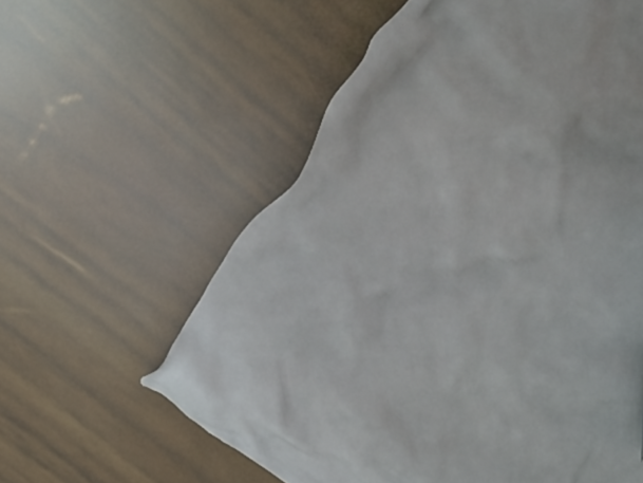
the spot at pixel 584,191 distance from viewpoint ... 21cm.
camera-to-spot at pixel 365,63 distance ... 19cm.
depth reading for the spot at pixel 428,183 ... 21cm.
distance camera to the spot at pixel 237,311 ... 21cm.
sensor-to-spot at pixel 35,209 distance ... 21cm.
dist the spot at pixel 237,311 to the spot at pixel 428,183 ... 5cm.
